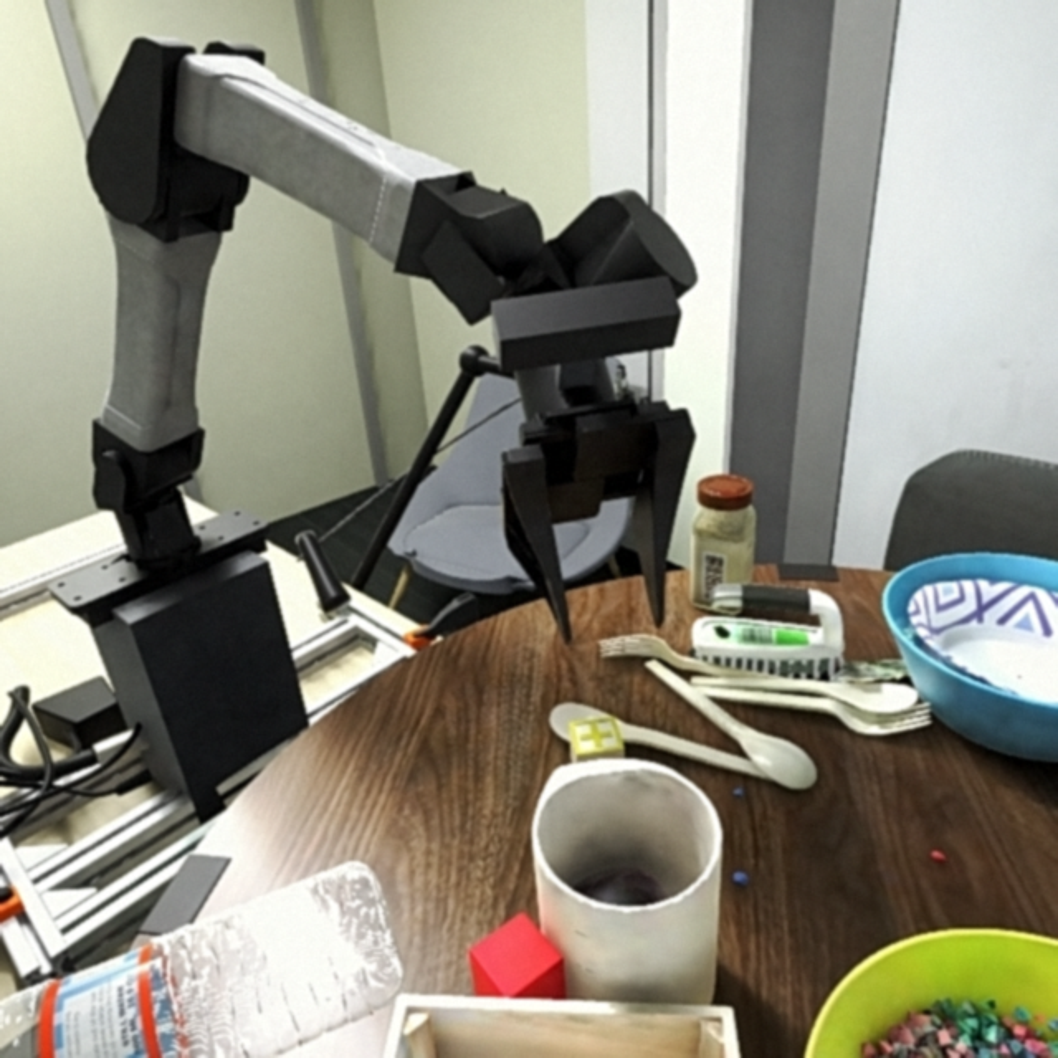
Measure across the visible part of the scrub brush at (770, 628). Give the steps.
Real size ~ 9.7 cm
Edge pixels: (704, 617), (842, 640)
Apparent size = sqrt((842 - 704)**2 + (640 - 617)**2) = 140 px
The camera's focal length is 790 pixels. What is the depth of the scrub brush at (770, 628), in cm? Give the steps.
Distance from the camera = focal length * real size / apparent size = 790 * 9.7 / 140 = 54.7 cm
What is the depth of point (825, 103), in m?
1.824
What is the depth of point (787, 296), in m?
2.063
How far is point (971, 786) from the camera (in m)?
0.471
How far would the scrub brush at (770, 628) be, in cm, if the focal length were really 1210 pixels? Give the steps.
Distance from the camera = focal length * real size / apparent size = 1210 * 9.7 / 140 = 83.8 cm
